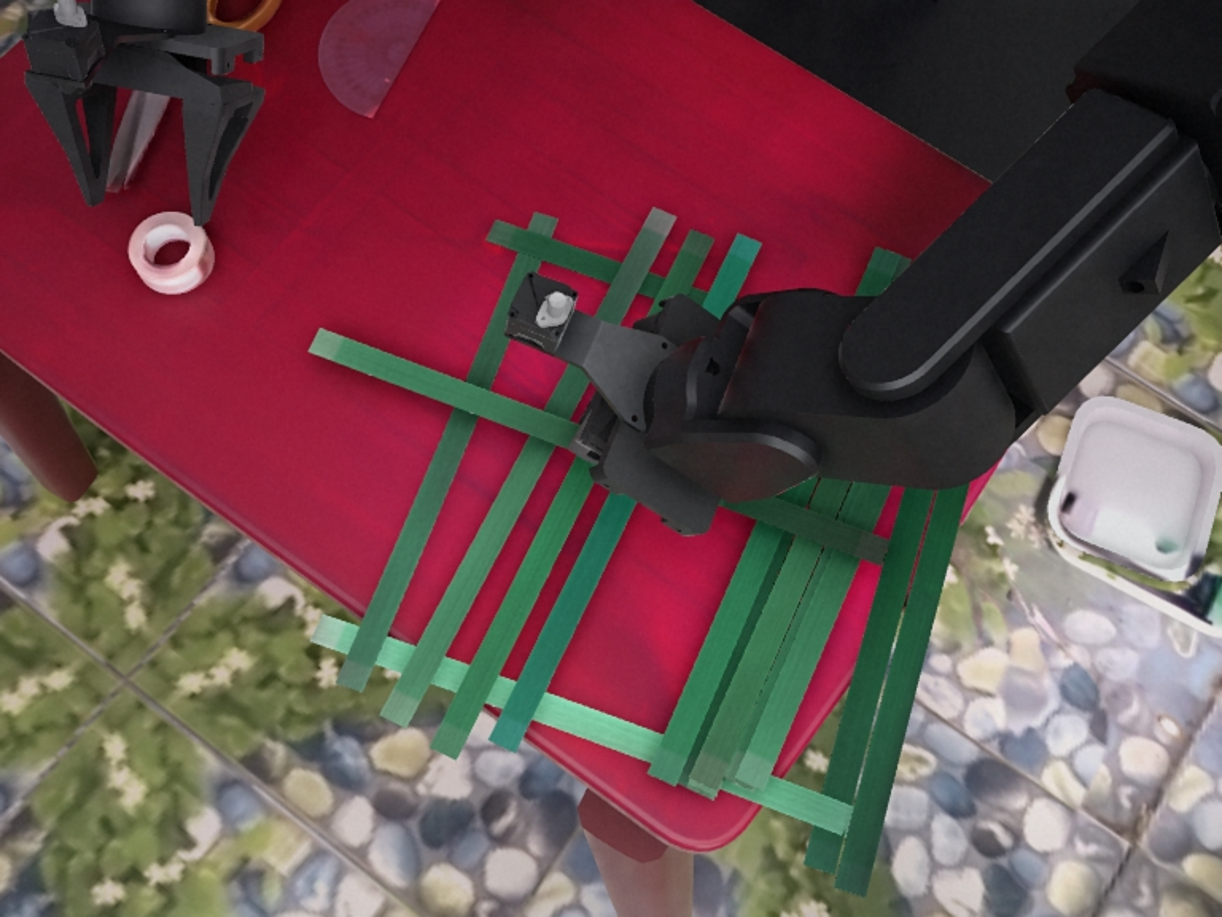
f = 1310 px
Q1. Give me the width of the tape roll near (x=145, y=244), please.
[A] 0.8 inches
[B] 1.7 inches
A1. B

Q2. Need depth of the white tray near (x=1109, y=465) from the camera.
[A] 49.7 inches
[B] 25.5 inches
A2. A

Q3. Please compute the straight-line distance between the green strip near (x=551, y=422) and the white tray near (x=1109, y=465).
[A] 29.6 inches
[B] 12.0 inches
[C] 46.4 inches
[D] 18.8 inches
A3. A

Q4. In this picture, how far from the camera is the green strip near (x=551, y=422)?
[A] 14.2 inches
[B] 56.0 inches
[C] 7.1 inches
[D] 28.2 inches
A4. D

